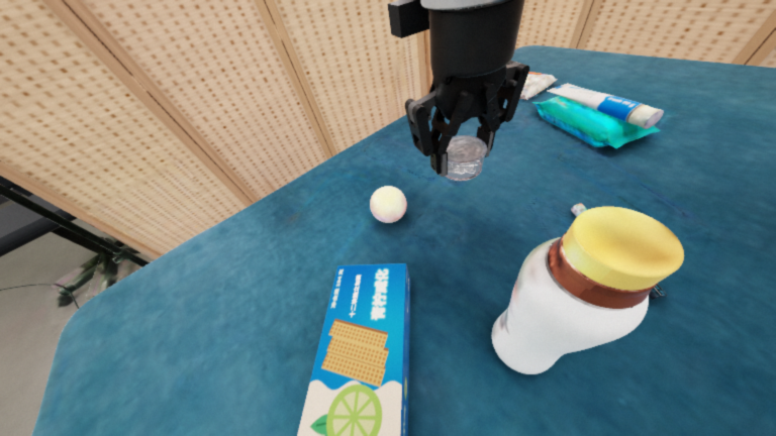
[INFO] true width of the white ball: 6.1 cm
[INFO] the white ball depth estimate: 37.2 cm
[INFO] depth of the white bottle at x=587, y=315: 12.6 cm
[INFO] the teal tissue pack depth (from camera): 41.9 cm
[INFO] depth of the blue cookie box: 27.8 cm
